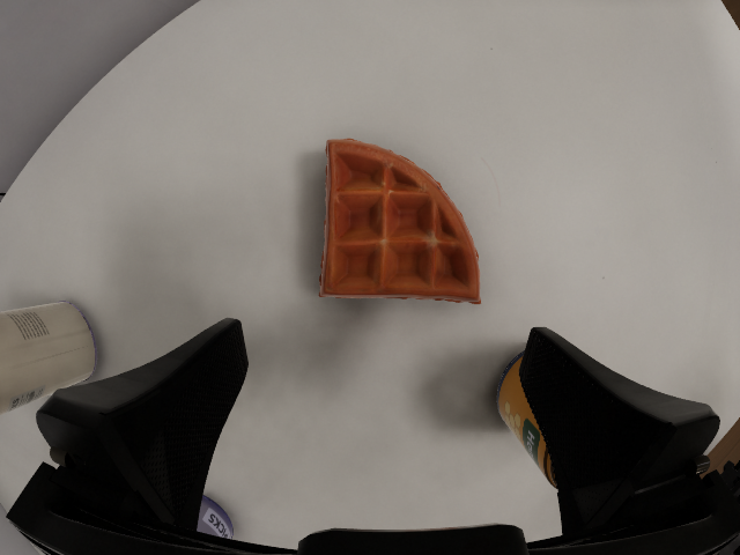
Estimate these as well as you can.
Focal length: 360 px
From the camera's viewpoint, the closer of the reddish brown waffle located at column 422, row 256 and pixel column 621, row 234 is the reddish brown waffle located at column 422, row 256.
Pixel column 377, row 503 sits 0.225 m from the camera.
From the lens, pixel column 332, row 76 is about 0.198 m away.
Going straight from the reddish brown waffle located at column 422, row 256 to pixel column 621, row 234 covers 0.154 m.
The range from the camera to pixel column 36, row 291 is 0.211 m.
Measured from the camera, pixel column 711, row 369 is 0.218 m away.
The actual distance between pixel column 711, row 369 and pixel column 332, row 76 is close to 0.404 m.
